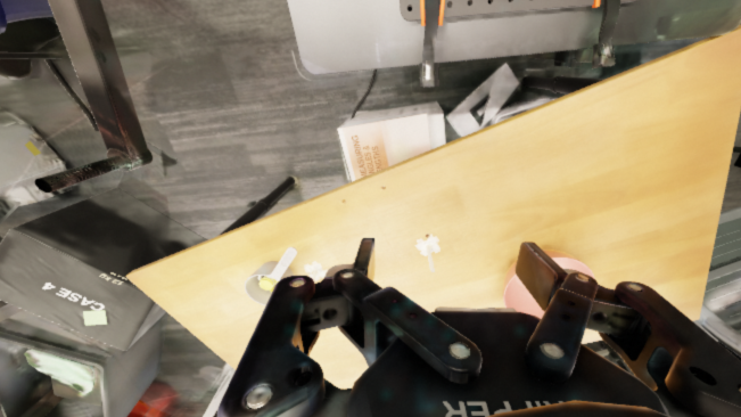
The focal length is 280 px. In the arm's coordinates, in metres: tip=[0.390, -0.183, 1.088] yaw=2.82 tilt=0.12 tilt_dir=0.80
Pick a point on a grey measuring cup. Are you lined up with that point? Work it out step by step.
Grey measuring cup: pixel (283, 269)
Going straight down, the gripper lands at: (420, 97)
Gap right in the image ~ -0.257 m
Gap up in the image ~ -0.247 m
Image right, in the arm's axes = (cos(yaw), sin(yaw)) = (cos(2.82), sin(2.82)) = (-0.949, 0.316)
Image up, in the arm's axes = (-sin(yaw), cos(yaw)) = (-0.316, -0.949)
Move = gap right * image right + gap up * image up = -0.257 * (-0.949, 0.316) + (-0.247) * (-0.316, -0.949) = (0.322, 0.153) m
New position = tip + move = (0.390, -0.183) + (0.322, 0.153) = (0.712, -0.030) m
Length of the move = sqrt(0.322**2 + 0.153**2) = 0.357 m
Lined up (within 0.02 m)? 0.357 >= 0.02, so no
